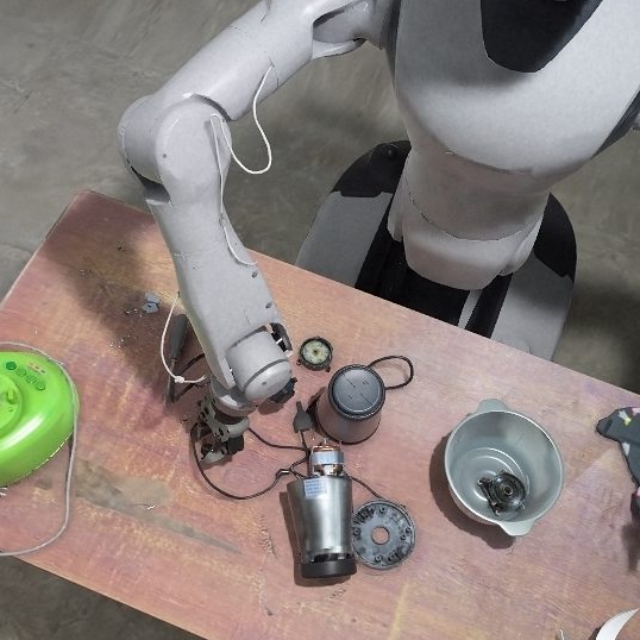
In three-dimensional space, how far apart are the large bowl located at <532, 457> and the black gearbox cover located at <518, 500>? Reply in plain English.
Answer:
Best guess: 7 centimeters.
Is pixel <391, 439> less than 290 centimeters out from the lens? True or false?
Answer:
True
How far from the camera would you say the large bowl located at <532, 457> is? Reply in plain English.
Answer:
About 141 centimeters from the camera.
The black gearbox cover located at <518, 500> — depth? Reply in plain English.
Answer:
Roughly 139 centimeters.
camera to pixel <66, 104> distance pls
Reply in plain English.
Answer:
The depth is 255 centimeters.
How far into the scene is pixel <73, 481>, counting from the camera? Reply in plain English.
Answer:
Roughly 137 centimeters.
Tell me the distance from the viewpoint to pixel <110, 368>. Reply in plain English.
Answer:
It's 146 centimeters away.
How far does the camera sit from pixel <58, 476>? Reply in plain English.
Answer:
Approximately 137 centimeters.
